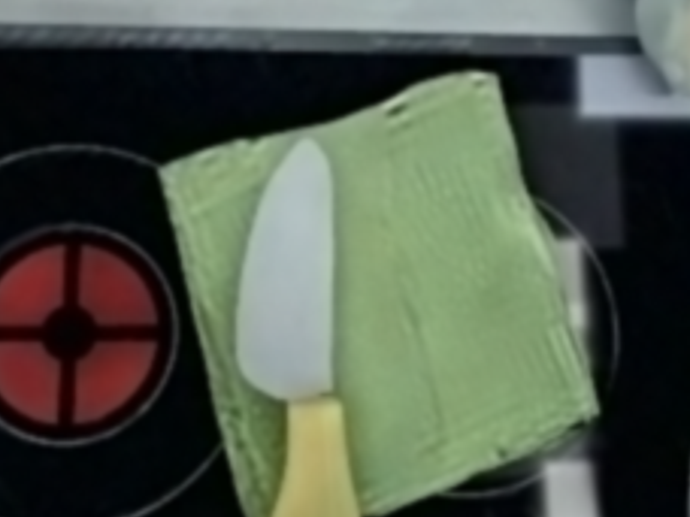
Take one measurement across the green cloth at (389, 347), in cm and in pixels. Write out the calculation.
Real size ≈ 10.7 cm
Endpoints: (321, 124), (434, 492)
Size in pixels = √((434 − 321)² + (492 − 124)²) = 385 px
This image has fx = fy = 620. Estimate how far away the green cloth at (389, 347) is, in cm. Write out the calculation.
Depth = focal length × real size ÷ size in pixels = 620 × 10.7 ÷ 385 = 17.2 cm
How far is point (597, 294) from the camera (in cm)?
18.4
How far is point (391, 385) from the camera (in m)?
0.171
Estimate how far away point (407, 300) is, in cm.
17.4
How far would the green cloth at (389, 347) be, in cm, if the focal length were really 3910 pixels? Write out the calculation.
Depth = focal length × real size ÷ size in pixels = 3910 × 10.7 ÷ 385 = 108.7 cm
